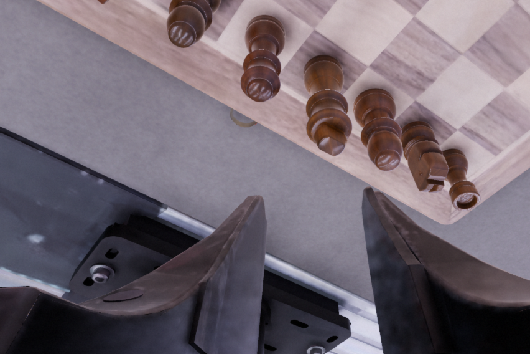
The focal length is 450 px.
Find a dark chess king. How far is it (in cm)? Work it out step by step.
Position in the image: (324, 70)
Endpoints: (306, 106), (348, 104)
Apparent size = √((348 - 306)² + (106 - 104)²) = 42 px
Actual size ≈ 1.7 cm
Distance = focal length · actual size / apparent size = 450 · 1.7 / 42 = 18.2 cm
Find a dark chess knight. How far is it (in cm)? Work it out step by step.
Position in the image: (431, 174)
Endpoints: (407, 164), (441, 150)
Apparent size = √((441 - 407)² + (164 - 150)²) = 37 px
Actual size ≈ 1.8 cm
Distance = focal length · actual size / apparent size = 450 · 1.8 / 37 = 21.9 cm
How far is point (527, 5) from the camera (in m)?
0.191
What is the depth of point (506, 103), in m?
0.223
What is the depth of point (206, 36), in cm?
19.4
